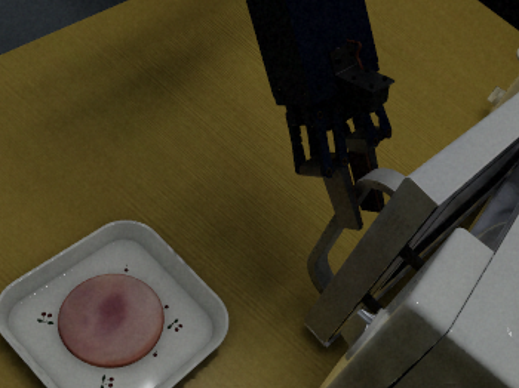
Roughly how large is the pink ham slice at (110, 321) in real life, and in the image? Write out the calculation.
Actual size ~ 8.5 cm
Endpoints: (58, 321), (164, 321)
Size in the image = 164 - 58 = 106 px
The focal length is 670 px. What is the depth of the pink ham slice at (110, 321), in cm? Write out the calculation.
Distance from the camera = focal length * actual size / size in the image = 670 * 8.5 / 106 = 53.7 cm
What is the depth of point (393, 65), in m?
0.958
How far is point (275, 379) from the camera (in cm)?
59.7
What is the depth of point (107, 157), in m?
0.678
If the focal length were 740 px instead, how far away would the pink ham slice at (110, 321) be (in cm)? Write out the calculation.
Distance from the camera = focal length * actual size / size in the image = 740 * 8.5 / 106 = 59.3 cm
